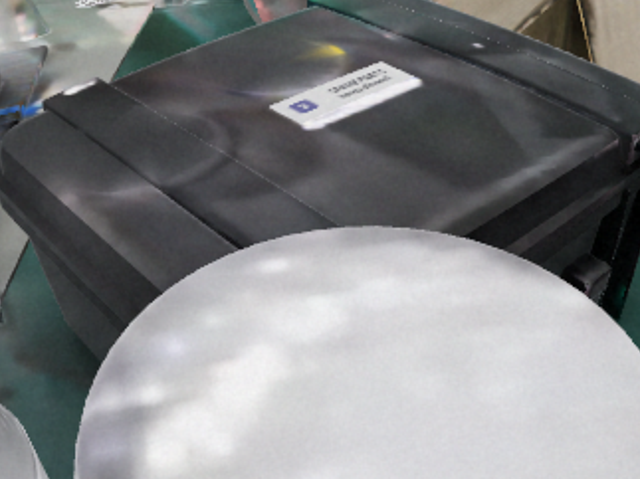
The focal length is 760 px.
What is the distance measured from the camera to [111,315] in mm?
263

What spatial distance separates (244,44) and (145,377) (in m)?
0.353

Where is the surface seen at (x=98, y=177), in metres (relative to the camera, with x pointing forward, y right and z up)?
(0.288, -0.086, 0.026)

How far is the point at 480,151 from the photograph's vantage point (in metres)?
0.295

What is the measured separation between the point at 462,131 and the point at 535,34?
1.052 feet

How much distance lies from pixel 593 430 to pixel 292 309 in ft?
0.072

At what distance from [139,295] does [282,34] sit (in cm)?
19.5

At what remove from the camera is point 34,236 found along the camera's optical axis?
0.305 meters

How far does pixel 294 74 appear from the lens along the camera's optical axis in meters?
0.350

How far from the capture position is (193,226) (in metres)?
0.259

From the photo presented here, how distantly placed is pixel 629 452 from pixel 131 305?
0.227 metres

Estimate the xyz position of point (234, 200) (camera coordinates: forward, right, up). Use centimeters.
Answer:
(26.6, -3.0, 1.4)

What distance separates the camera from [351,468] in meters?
0.042

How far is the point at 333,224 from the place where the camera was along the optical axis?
0.253m

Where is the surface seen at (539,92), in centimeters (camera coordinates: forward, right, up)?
(33.4, 9.9, 6.9)

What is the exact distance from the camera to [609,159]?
30.6 cm

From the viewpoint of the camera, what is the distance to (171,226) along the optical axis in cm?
25.9
